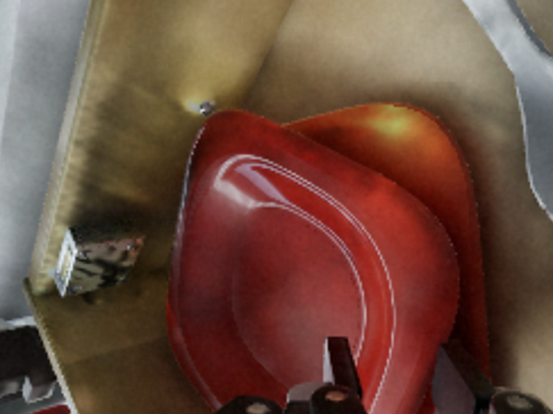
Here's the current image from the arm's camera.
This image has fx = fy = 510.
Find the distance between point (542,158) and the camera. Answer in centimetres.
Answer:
about 13.4 centimetres
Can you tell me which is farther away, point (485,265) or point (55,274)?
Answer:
point (55,274)
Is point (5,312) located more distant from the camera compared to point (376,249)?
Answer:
yes
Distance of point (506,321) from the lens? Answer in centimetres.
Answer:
about 16.0 centimetres
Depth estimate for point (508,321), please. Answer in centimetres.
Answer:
about 15.9 centimetres
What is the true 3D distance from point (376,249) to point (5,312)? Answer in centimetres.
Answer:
about 23.0 centimetres
